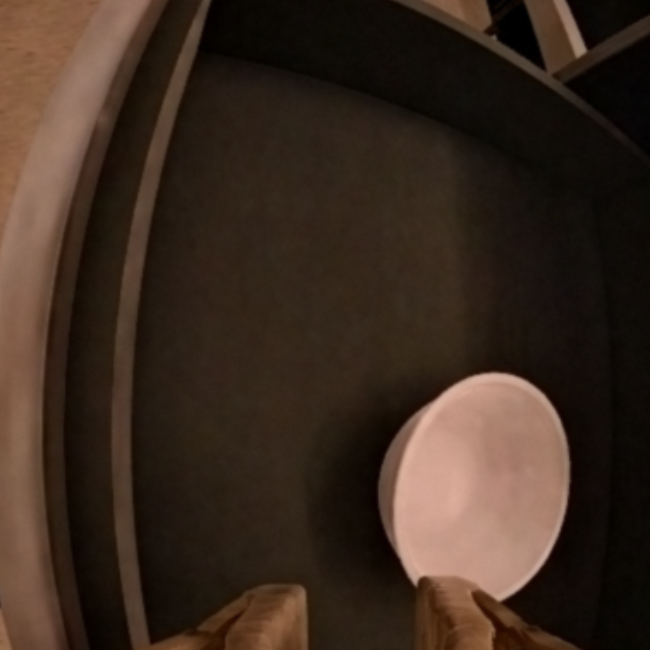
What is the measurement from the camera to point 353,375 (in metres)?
0.25

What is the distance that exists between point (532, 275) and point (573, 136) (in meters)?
0.14

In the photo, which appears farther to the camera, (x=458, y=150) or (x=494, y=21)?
(x=494, y=21)

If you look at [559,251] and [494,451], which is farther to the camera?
[559,251]

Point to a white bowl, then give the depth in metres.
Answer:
(449,482), 0.258 metres

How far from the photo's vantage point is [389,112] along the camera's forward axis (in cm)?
30.4

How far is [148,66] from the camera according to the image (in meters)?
0.14

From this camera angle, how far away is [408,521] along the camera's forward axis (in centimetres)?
23.6

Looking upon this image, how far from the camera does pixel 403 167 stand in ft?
0.98

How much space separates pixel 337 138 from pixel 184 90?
111mm

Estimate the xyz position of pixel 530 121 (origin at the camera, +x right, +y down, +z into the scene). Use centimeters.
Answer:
(16.7, -17.8, 30.1)

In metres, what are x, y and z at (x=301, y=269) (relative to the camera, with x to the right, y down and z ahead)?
(-0.014, -0.033, 0.252)

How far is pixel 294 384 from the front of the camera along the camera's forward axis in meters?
0.24

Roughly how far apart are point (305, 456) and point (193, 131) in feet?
0.69

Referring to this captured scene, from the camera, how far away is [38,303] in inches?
3.70

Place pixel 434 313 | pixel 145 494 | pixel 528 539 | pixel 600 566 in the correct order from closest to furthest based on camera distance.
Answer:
1. pixel 145 494
2. pixel 528 539
3. pixel 434 313
4. pixel 600 566

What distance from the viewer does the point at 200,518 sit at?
20.3cm

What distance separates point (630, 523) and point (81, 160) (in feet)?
1.60
